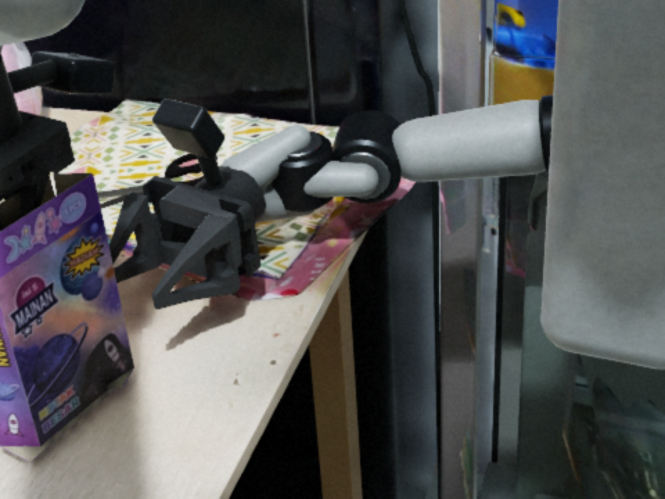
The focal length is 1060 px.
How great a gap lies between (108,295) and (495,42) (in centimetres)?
48.0

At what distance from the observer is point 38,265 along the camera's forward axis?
697mm

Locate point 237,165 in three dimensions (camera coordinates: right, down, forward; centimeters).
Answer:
(-7.8, -6.9, 87.3)

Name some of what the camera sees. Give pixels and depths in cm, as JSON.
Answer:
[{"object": "purple printed cardboard box", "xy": [29, 373], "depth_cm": 71.5}]

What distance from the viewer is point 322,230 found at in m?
0.971

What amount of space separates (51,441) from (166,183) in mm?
227

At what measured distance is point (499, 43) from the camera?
103.2 centimetres

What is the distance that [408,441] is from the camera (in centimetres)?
152.0

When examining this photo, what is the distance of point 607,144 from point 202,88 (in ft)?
2.262

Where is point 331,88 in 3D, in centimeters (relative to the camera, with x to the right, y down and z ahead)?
(-0.1, -17.2, 113.5)

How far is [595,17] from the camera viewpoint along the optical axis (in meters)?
0.536

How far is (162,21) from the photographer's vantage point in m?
1.152

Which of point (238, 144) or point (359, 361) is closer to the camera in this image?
point (238, 144)

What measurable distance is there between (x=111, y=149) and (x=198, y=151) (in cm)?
33.7

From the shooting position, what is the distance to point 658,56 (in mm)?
535

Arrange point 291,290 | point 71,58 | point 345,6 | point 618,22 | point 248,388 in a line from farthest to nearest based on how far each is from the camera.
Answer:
point 345,6
point 291,290
point 248,388
point 71,58
point 618,22

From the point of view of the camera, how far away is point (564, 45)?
1.825 feet

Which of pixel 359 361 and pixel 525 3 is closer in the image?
pixel 525 3
